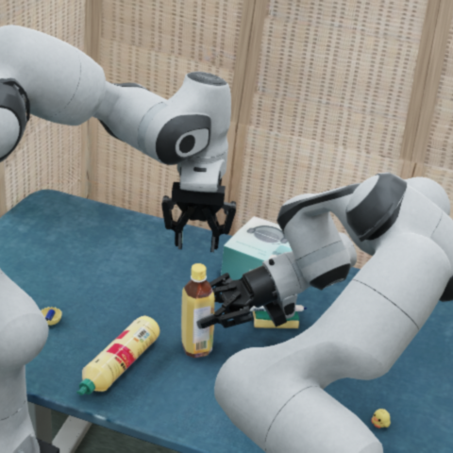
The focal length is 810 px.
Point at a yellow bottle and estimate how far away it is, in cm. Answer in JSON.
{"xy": [100, 369], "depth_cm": 153.0}
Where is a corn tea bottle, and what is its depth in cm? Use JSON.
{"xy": [192, 301], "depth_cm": 157.5}
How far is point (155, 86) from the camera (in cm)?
225.4
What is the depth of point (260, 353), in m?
1.09
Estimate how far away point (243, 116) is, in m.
2.16
